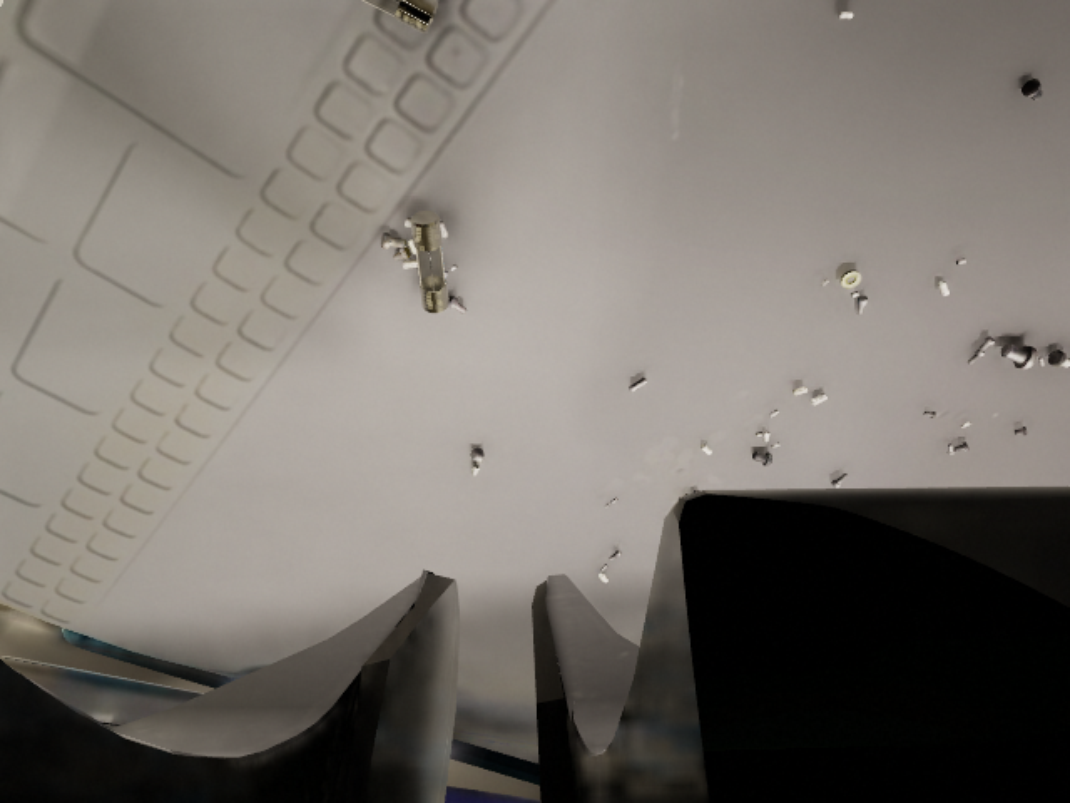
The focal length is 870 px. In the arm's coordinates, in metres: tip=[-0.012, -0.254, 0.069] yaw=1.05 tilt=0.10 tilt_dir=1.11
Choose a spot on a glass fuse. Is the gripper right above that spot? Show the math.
Glass fuse: at (435, 285)
Going straight down, the gripper lands at: (473, 326)
Error right in the image ≈ -0.007 m
Error up in the image ≈ 0.014 m
Image right, in the arm's axes = (cos(yaw), sin(yaw)) = (cos(1.05), sin(1.05)) = (0.498, 0.867)
Image up, in the arm's axes = (-sin(yaw), cos(yaw)) = (-0.867, 0.498)
Move = error right × image right + error up × image up = -0.007 × (0.498, 0.867) + 0.014 × (-0.867, 0.498) = (-0.016, 0.001) m
New position = tip + move = (-0.012, -0.254) + (-0.016, 0.001) = (-0.028, -0.253) m
Length of the move = √((-0.016)² + 0.001²) = 0.016 m
Lined up (within 0.02 m)? 0.016 < 0.02, so yes
